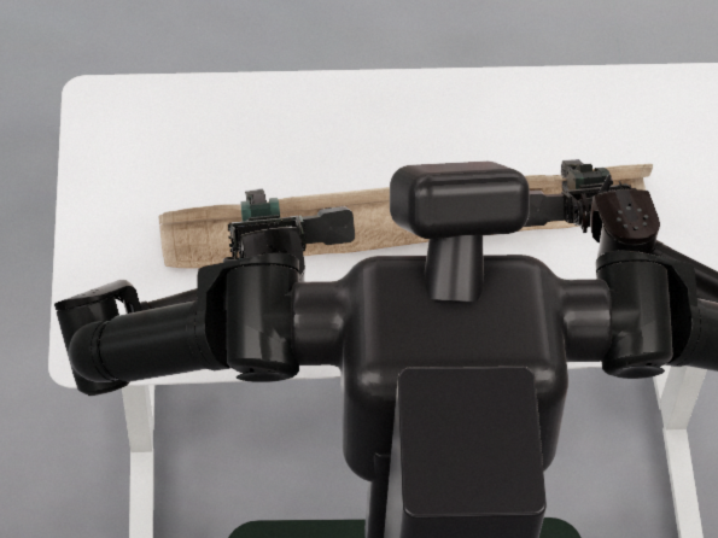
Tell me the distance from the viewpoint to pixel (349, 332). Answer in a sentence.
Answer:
The depth of pixel (349, 332) is 2.15 metres.
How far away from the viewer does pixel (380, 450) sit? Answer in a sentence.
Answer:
The camera is separated from pixel (380, 450) by 2.16 metres.
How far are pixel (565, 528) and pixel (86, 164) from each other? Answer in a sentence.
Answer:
Pixel (565, 528) and pixel (86, 164) sit about 1.01 metres from each other.
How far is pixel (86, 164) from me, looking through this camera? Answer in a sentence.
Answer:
From the viewpoint of this photo, pixel (86, 164) is 2.98 metres away.
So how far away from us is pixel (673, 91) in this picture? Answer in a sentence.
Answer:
From where the picture was taken, pixel (673, 91) is about 3.10 metres away.
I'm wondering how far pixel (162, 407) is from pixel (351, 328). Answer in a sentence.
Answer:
The segment joining pixel (351, 328) and pixel (162, 407) has a length of 1.56 metres.
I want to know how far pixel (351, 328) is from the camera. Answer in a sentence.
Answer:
Pixel (351, 328) is at a depth of 2.15 metres.
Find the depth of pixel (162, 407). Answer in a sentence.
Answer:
From the lens, pixel (162, 407) is about 3.65 metres away.
